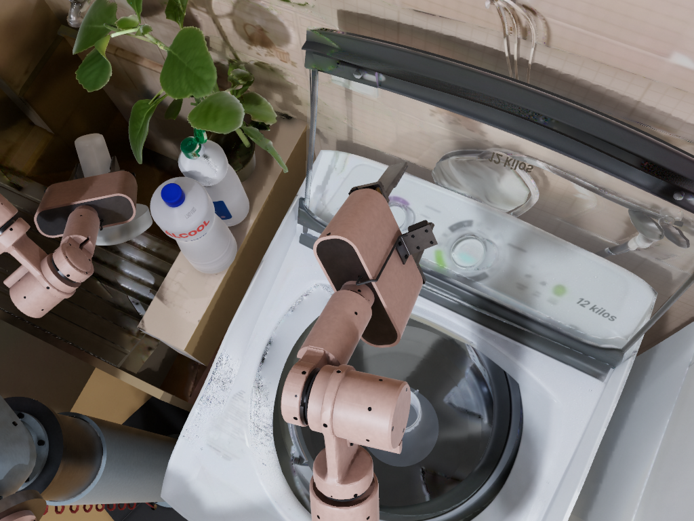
**Has the looped cable at pixel (497, 3) got more than 200 centimetres of space between it and the camera?
[A] No
[B] Yes**
[A] No

**how far is the green potted plant at pixel (179, 74) from the translucent white bottle at pixel (213, 236) in real life
[A] 59.4 centimetres
[B] 114.8 centimetres
[C] 222.0 centimetres
[D] 30.7 centimetres**
[D] 30.7 centimetres

**If you measured from the camera, how much farther would the translucent white bottle at pixel (213, 236) be than the green potted plant at pixel (179, 74)?
[A] 168.3 centimetres
[B] 87.5 centimetres
[C] 23.7 centimetres
[D] 45.5 centimetres**
[C] 23.7 centimetres

**Tell me the distance between the camera and the surface at (60, 467).
[A] 55.7 centimetres
[B] 115.9 centimetres
[C] 241.3 centimetres
[D] 26.7 centimetres**
[B] 115.9 centimetres

